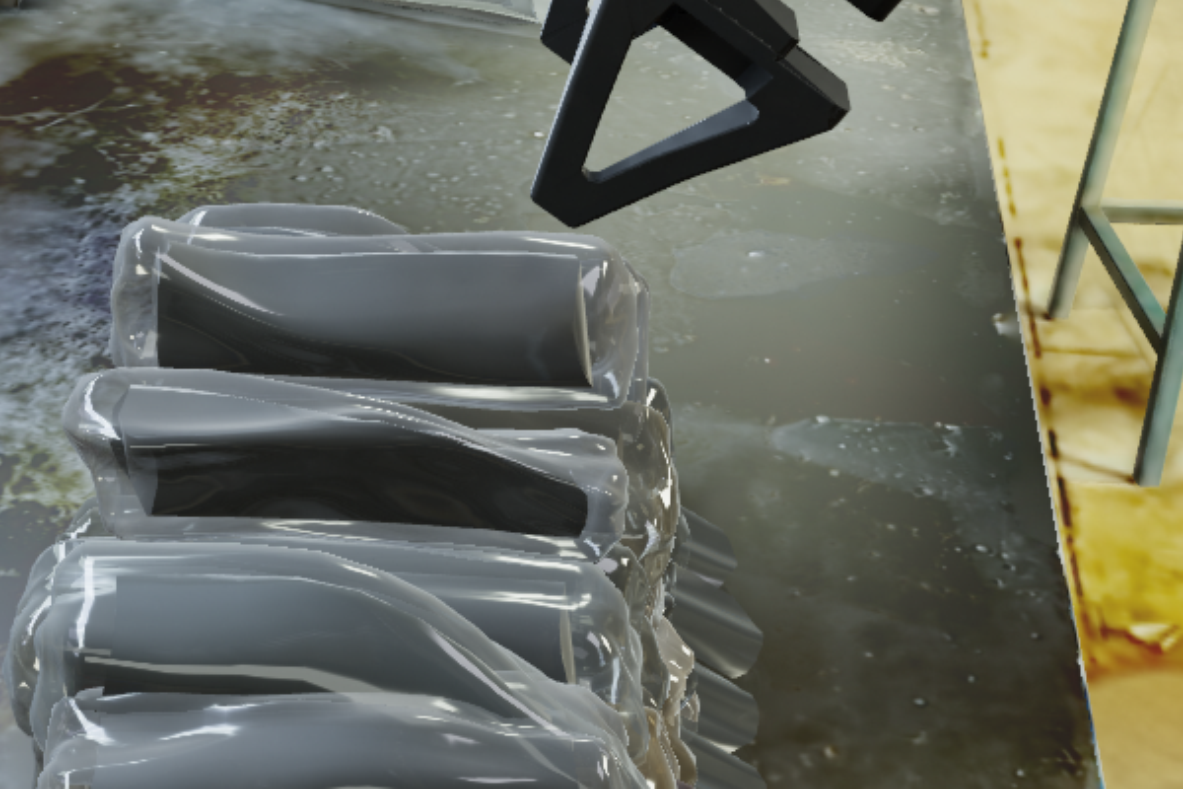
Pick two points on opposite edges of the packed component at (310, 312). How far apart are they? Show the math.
True size ≈ 14.6 cm
Edge pixels: (110, 305), (636, 325)
Apparent size = √((636 - 110)² + (325 - 305)²) = 526 px
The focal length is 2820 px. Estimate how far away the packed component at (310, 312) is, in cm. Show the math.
Depth = focal length × true size / apparent size = 2820 × 14.6 / 526 = 78.3 cm
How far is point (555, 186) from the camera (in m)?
0.69
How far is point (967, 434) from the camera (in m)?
1.14
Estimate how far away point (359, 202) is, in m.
1.31
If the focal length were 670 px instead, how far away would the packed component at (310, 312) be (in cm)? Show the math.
Depth = focal length × true size / apparent size = 670 × 14.6 / 526 = 18.6 cm
